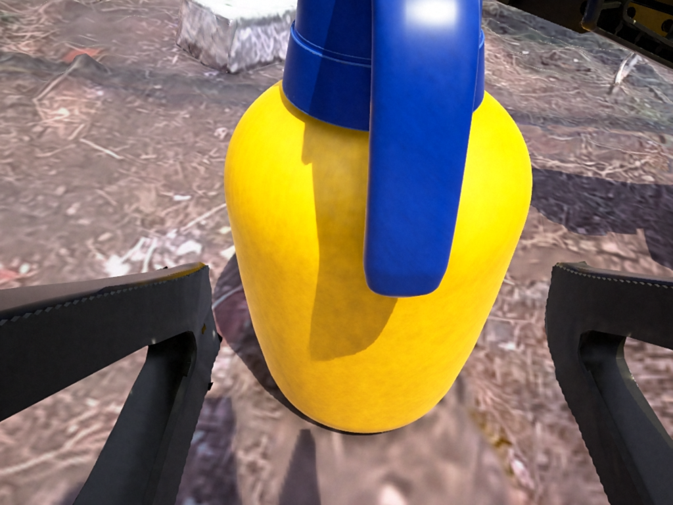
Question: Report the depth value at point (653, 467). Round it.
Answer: about 0.06m

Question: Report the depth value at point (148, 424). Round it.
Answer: about 0.07m

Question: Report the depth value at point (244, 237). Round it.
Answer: about 0.19m

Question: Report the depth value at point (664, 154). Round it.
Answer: about 0.54m

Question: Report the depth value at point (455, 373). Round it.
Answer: about 0.25m

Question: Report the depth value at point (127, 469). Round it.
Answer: about 0.06m

